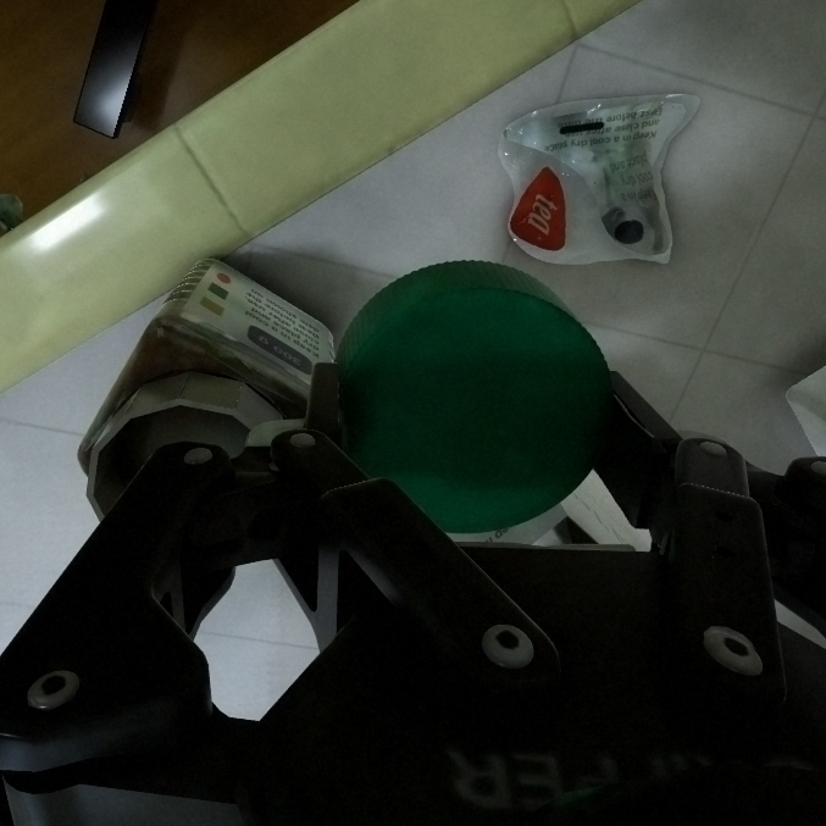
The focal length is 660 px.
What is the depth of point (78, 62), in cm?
107.4
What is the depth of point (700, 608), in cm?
8.1
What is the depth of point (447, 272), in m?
0.152
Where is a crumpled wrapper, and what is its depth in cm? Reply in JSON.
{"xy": [599, 131], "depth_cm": 27.1}
